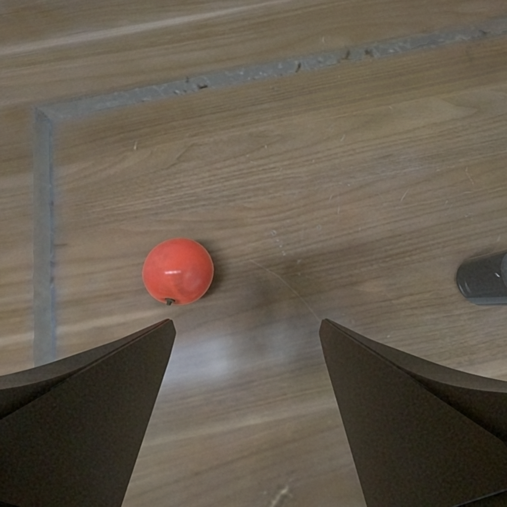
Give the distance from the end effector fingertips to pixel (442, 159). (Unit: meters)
roughly 0.281 m
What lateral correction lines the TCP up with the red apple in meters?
0.055 m left
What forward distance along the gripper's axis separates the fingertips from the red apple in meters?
roughly 0.073 m
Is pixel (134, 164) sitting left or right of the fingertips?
left
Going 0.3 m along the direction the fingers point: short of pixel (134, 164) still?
no
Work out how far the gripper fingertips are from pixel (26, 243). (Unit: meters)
roughly 0.266 m
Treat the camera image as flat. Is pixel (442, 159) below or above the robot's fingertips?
above
